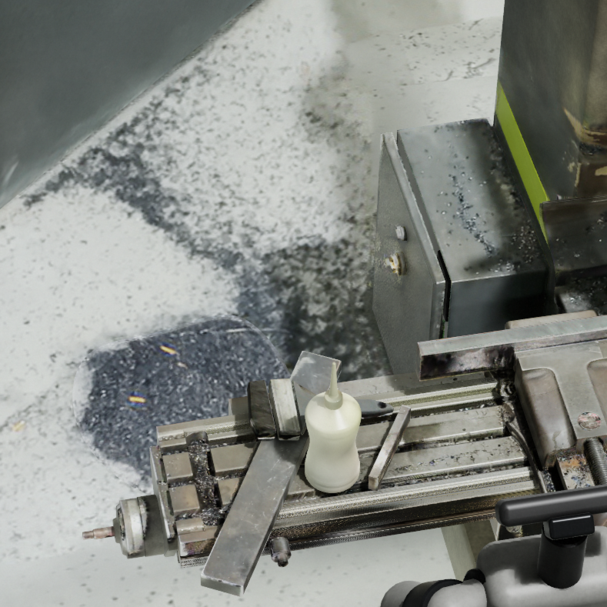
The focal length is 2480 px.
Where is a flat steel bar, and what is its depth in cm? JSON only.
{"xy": [270, 486], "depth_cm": 365.7}
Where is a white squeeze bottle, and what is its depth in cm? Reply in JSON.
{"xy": [330, 457], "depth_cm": 363.5}
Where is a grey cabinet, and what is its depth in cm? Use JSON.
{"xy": [413, 276], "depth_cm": 443.9}
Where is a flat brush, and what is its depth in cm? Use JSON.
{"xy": [288, 404], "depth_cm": 374.1}
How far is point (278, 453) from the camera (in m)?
3.701
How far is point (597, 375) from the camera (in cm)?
377.0
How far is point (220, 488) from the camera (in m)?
3.684
